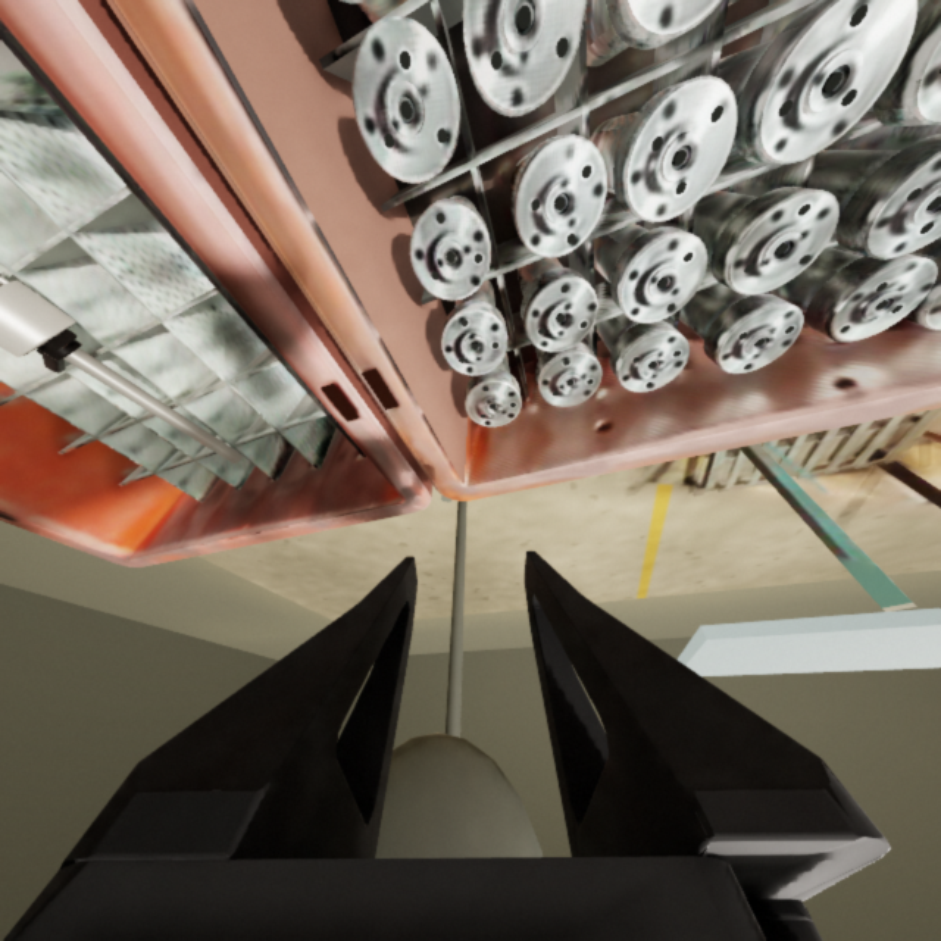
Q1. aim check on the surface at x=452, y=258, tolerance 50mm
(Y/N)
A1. N

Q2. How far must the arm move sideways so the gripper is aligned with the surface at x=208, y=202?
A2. 81mm left

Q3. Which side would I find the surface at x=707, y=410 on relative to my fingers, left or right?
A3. right

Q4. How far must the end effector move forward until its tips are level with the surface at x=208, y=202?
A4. 37mm

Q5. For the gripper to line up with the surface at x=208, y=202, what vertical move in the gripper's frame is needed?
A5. 115mm up

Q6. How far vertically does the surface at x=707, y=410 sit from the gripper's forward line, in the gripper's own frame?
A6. 37mm up

